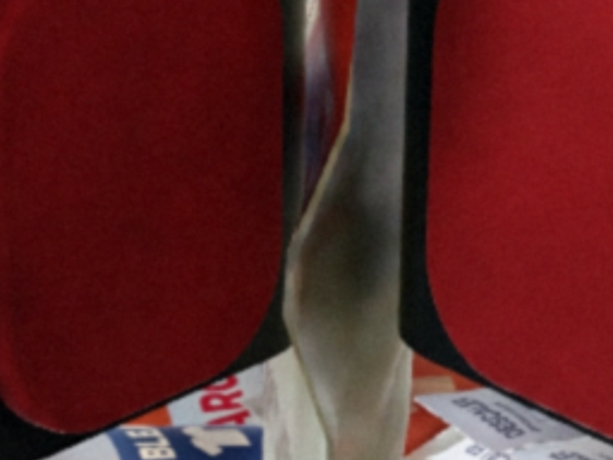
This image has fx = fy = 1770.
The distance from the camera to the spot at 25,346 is 11.7 centimetres.
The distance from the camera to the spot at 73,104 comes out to 11.7 centimetres.
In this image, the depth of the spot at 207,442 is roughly 98.5 centimetres.
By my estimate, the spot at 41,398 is 11.9 centimetres from the camera.
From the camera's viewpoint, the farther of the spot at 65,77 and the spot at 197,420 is the spot at 197,420.
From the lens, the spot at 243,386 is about 112.6 centimetres away.
